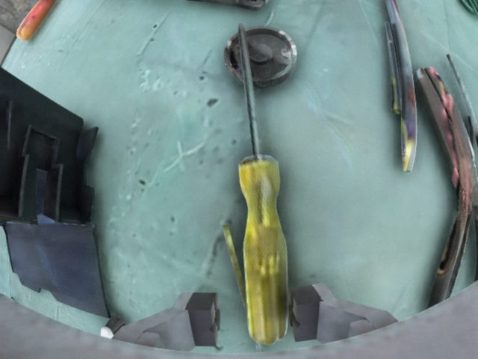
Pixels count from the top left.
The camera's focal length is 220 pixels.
Along the gripper's axis, how far is the thin yellowish rod at (230, 243) ahead of the jaws?
0.5 inches.

Where along the depth axis is the surface at (112, 247), counting from the camera?
Options: 2.3 inches | 4.4 inches
4.4 inches

How far off is the surface at (158, 259) from the hand's fingertips?
Options: 4.6 inches | 2.1 inches
2.1 inches

Report the horizontal and vertical correction that brings the gripper in line with the thin yellowish rod at (230, 243).
Options: 0.4 inches to the left, then 1.0 inches down | 0.4 inches to the left, then 1.0 inches up
0.4 inches to the left, then 1.0 inches up

